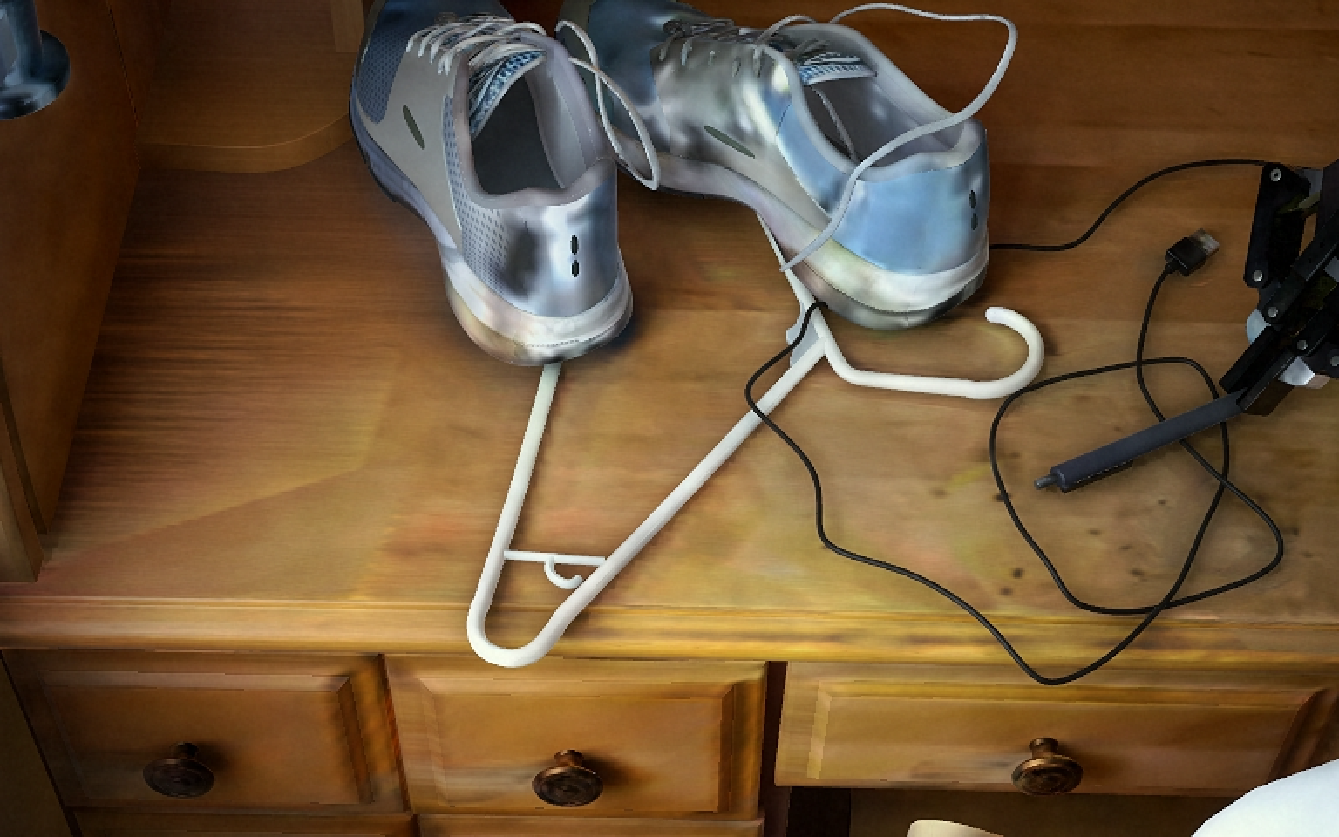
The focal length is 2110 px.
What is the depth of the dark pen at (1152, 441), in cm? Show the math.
Actual size: about 10.7 cm
Endpoints: (1035, 489), (1239, 406)
Apparent size = sqrt((1239 - 1035)^2 + (489 - 406)^2) = 220 px
Distance from the camera = focal length * actual size / apparent size = 2110 * 10.7 / 220 = 102.6 cm
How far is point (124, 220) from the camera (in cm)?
107.5
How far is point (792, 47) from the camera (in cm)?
103.6
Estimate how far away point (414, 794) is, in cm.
104.7
